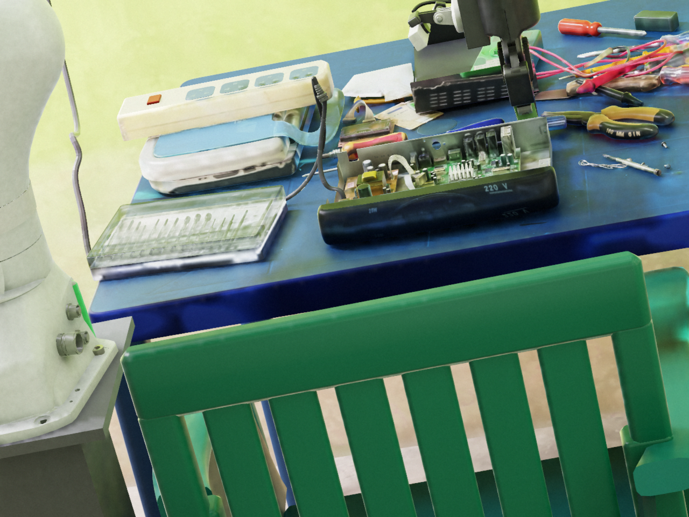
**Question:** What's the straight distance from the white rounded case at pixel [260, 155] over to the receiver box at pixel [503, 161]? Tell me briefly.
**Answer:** Looks like 0.31 m.

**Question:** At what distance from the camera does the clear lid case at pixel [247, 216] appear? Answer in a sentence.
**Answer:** It's about 2.29 m away.

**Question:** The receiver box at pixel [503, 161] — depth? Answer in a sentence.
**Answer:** The camera is 2.31 m from the receiver box at pixel [503, 161].

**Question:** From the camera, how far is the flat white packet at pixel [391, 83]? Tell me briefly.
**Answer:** Maybe 2.62 m.

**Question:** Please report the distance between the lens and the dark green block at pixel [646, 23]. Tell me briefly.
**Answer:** 2.62 m or so.

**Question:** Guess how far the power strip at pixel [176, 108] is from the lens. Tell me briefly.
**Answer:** 2.52 m or so.

